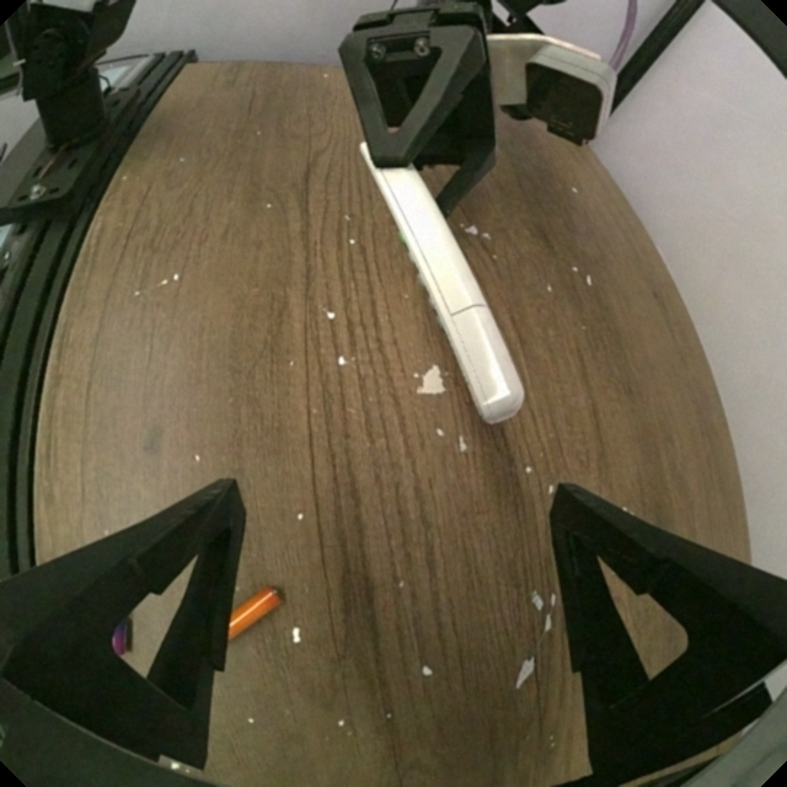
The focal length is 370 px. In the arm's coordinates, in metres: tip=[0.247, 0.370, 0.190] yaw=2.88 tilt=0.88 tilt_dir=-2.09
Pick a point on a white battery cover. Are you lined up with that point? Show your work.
White battery cover: pixel (481, 327)
Going straight down, the gripper lands at: (338, 518)
Gap right in the image ≈ 0.024 m
Gap up in the image ≈ 0.055 m
Image right, in the arm's axes = (cos(yaw), sin(yaw)) = (cos(2.88), sin(2.88)) = (-0.966, 0.259)
Image up, in the arm's axes = (-sin(yaw), cos(yaw)) = (-0.259, -0.966)
Move = gap right × image right + gap up × image up = 0.024 × (-0.966, 0.259) + 0.055 × (-0.259, -0.966) = (-0.037, -0.047) m
Goal = tip + move = (0.247, 0.370) + (-0.037, -0.047) = (0.210, 0.323) m
Length of the move = √((-0.037)² + (-0.047)²) = 0.060 m
Lined up (within 0.02 m)? 0.060 ≥ 0.02, so no
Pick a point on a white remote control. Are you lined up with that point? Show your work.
White remote control: pixel (422, 239)
Going straight down, the gripper lands at: (338, 518)
Gap right in the image ≈ 0.005 m
Gap up in the image ≈ 0.088 m
Image right, in the arm's axes = (cos(yaw), sin(yaw)) = (cos(2.88), sin(2.88)) = (-0.966, 0.259)
Image up, in the arm's axes = (-sin(yaw), cos(yaw)) = (-0.259, -0.966)
Move = gap right × image right + gap up × image up = 0.005 × (-0.966, 0.259) + 0.088 × (-0.259, -0.966) = (-0.028, -0.084) m
Goal = tip + move = (0.247, 0.370) + (-0.028, -0.084) = (0.219, 0.286) m
Length of the move = √((-0.028)² + (-0.084)²) = 0.089 m
Lined up (within 0.02 m)? 0.089 ≥ 0.02, so no
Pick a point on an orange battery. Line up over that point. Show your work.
Orange battery: pixel (246, 620)
Going straight down, the gripper lands at: (338, 518)
Gap right in the image ≈ -0.047 m
Gap up in the image ≈ -0.056 m
Image right, in the arm's axes = (cos(yaw), sin(yaw)) = (cos(2.88), sin(2.88)) = (-0.966, 0.259)
Image up, in the arm's axes = (-sin(yaw), cos(yaw)) = (-0.259, -0.966)
Move = gap right × image right + gap up × image up = -0.047 × (-0.966, 0.259) + (-0.056) × (-0.259, -0.966) = (0.060, 0.042) m
Goal = tip + move = (0.247, 0.370) + (0.060, 0.042) = (0.307, 0.412) m
Length of the move = √(0.060² + 0.042²) = 0.073 m
Lined up before moving (within 0.02 m)? 0.073 ≥ 0.02, so no
